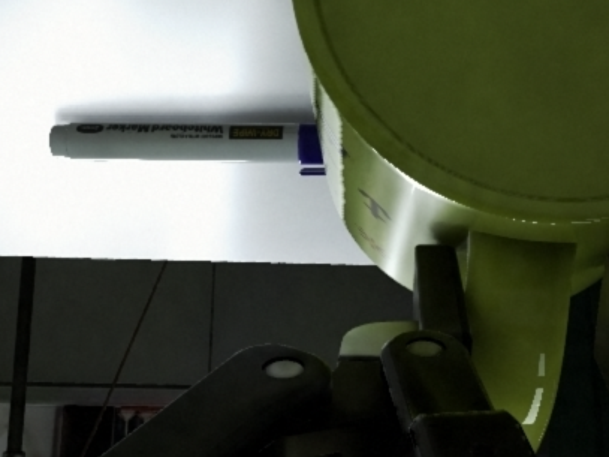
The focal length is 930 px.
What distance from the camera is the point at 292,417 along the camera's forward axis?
0.112m

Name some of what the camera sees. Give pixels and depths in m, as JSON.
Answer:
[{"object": "whiteboard marker", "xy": [267, 140], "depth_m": 0.349}]

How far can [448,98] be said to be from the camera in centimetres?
13.9

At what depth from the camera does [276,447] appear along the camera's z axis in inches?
4.56

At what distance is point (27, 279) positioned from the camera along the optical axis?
3.554 feet

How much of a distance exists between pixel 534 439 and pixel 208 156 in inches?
8.78

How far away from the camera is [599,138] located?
135 millimetres

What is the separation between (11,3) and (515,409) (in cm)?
18.7

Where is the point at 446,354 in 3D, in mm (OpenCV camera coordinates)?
(19, 16, 121)

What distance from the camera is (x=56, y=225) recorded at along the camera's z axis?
56.1 centimetres

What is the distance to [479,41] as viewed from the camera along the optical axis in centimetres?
14.0

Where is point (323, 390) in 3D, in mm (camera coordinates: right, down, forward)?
(3, 20, 115)

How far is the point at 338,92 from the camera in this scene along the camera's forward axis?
0.139 metres

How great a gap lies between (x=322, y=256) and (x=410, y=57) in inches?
20.01
